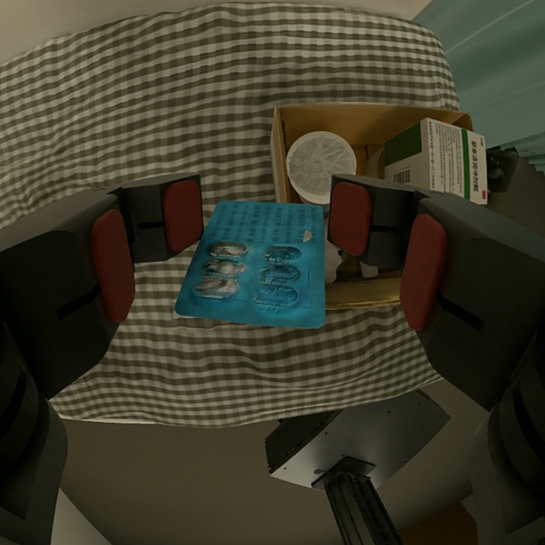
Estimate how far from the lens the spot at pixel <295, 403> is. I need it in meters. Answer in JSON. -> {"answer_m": 0.343}
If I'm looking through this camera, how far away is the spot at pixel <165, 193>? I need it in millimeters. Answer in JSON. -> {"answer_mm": 116}
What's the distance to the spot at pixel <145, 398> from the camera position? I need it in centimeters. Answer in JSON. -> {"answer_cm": 31.7}
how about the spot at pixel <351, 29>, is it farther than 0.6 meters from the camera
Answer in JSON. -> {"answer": false}
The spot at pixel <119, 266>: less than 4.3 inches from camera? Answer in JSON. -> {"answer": true}
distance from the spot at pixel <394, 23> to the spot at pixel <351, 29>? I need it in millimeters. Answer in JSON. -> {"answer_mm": 79}
